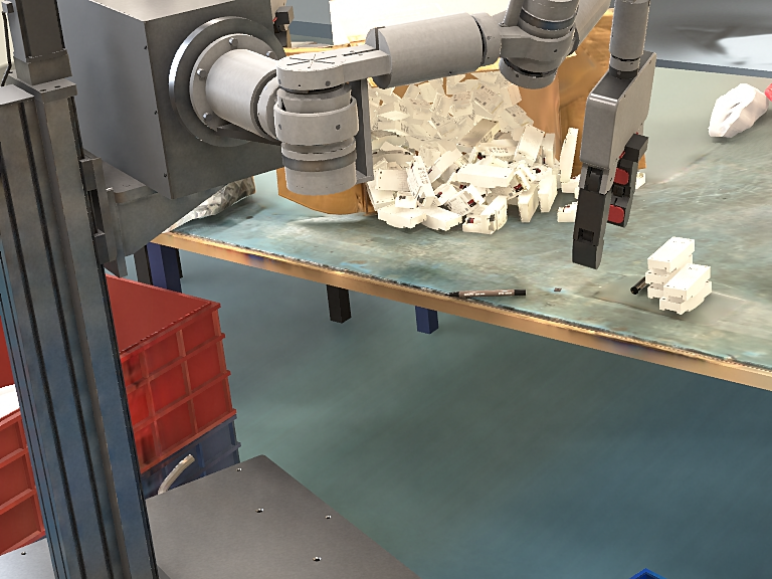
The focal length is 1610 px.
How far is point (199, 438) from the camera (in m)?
3.23
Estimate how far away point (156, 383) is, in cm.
311.3
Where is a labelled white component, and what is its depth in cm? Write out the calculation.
Pixel: (682, 286)
Edge pixels: (677, 272), (698, 293)
Size in the image = sqrt((698 - 677)^2 + (293 - 272)^2) = 30 px
Actual size: about 4.5 cm
Depth = focal length * actual size / size in the image = 1610 * 4.5 / 30 = 241.5 cm
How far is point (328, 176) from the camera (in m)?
1.88
